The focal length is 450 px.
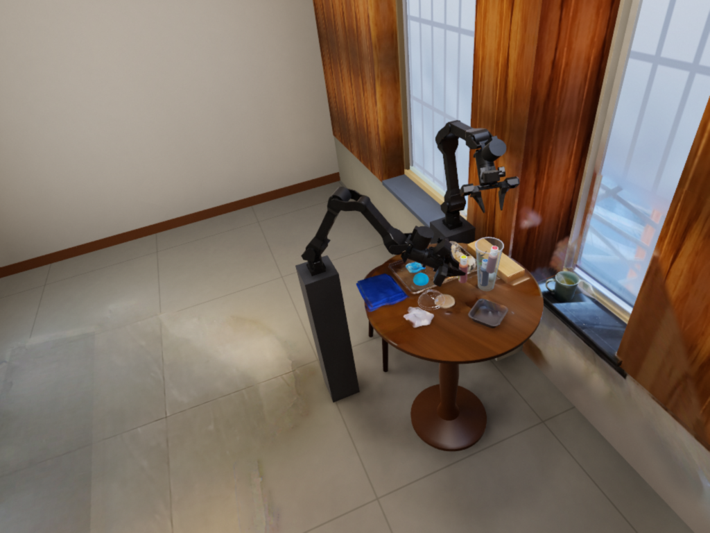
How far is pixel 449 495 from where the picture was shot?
5.862 feet

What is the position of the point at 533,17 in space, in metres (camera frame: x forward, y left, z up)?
(1.334, -0.531, 0.739)

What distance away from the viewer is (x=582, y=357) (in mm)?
1870

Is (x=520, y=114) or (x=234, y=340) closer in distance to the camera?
(x=520, y=114)

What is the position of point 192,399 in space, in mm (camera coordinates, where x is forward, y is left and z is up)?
(2308, 836, -683)

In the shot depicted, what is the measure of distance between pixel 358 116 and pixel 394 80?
46.8 centimetres

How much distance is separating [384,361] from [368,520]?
0.728m

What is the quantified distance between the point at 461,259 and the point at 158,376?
1.832 m

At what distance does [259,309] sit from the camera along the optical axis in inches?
109.91

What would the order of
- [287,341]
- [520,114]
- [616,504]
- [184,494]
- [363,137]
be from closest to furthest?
[520,114], [616,504], [184,494], [287,341], [363,137]

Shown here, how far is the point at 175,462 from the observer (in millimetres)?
2039

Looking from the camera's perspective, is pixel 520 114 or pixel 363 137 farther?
pixel 363 137

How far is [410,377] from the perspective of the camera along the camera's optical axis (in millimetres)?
2259

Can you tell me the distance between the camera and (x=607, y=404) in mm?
1814

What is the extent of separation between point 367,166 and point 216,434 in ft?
6.574

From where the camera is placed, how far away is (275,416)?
85.34 inches

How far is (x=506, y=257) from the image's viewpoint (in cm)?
166.5
